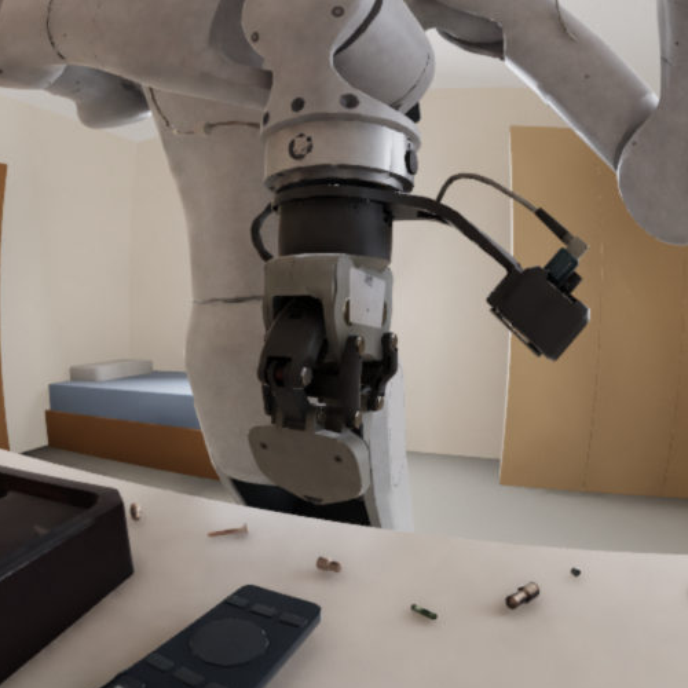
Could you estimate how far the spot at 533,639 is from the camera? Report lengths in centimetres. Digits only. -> 17.7
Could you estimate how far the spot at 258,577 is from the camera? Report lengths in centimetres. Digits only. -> 23.8
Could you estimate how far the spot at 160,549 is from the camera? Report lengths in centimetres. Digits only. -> 26.2
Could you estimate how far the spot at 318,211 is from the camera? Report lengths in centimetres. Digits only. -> 20.8
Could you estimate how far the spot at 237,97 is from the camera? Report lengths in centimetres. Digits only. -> 23.7
